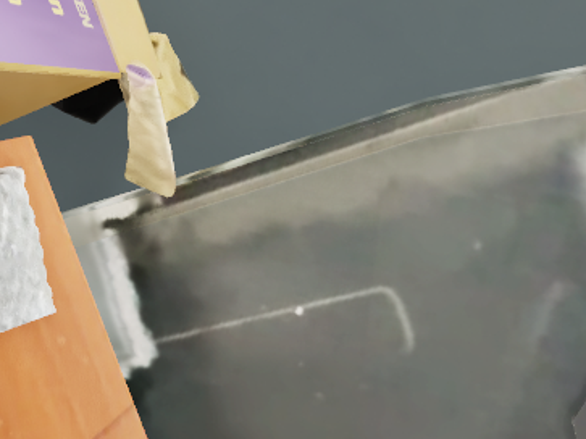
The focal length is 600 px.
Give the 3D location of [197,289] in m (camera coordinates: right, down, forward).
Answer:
(-0.064, 0.046, 0.396)

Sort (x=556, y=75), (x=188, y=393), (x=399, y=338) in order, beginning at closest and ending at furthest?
1. (x=556, y=75)
2. (x=399, y=338)
3. (x=188, y=393)

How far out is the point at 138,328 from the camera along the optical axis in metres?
0.414

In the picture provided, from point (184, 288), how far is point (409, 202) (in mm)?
156

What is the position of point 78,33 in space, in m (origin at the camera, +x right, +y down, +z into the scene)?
(-0.131, -0.113, 0.347)

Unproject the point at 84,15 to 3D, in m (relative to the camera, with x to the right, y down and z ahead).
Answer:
(-0.133, -0.130, 0.362)

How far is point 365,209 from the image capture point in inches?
14.06

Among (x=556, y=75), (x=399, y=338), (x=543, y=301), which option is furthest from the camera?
(x=399, y=338)

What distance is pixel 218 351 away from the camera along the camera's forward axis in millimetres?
404

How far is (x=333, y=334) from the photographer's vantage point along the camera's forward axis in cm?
38.3

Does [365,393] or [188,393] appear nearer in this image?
[365,393]

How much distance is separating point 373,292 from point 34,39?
9.50 inches

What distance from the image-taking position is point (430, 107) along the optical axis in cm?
33.1

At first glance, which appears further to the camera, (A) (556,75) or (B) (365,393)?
(B) (365,393)

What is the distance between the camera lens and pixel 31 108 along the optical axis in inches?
15.56

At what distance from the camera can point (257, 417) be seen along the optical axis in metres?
0.411

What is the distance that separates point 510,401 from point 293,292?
0.139m

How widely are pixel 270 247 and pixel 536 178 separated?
156 millimetres

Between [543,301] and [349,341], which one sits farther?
[349,341]

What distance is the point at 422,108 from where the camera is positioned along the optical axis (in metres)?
0.332

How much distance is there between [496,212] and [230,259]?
6.33 inches

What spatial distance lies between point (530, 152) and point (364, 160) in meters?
0.087

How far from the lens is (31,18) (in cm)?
30.3
